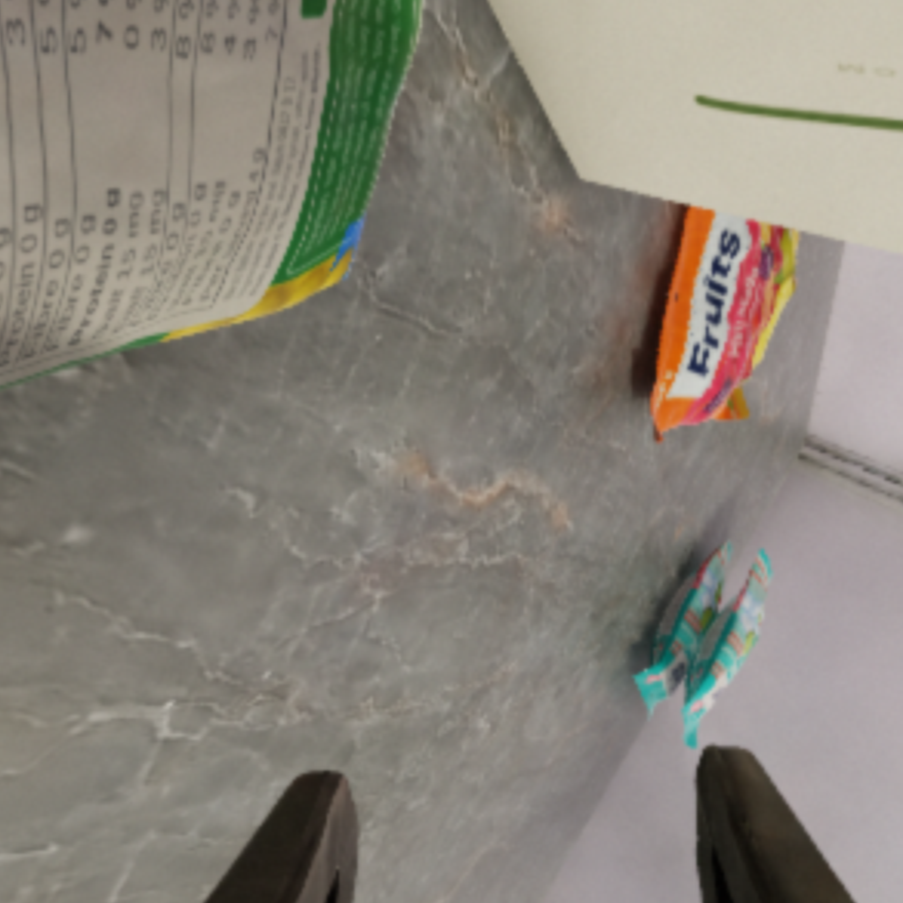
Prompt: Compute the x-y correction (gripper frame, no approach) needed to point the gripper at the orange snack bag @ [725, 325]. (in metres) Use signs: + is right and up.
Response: 0.10, -0.05

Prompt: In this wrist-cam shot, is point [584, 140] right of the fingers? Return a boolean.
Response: True

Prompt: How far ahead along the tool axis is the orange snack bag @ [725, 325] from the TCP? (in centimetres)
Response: 31

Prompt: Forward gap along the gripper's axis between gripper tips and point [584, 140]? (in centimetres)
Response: 19

